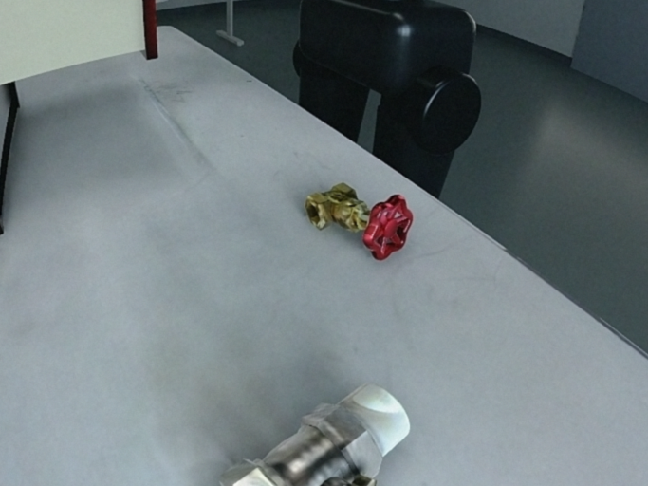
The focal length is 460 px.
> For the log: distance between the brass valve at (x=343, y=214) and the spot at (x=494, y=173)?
About 185.1 cm.
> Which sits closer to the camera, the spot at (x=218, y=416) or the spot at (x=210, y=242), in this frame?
The spot at (x=218, y=416).
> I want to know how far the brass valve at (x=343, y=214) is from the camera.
About 32.8 cm.
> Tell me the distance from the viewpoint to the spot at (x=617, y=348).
About 25.3 cm.
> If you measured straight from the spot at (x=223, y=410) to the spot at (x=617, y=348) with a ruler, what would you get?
About 24.8 cm.
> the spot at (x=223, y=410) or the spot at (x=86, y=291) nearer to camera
The spot at (x=223, y=410).
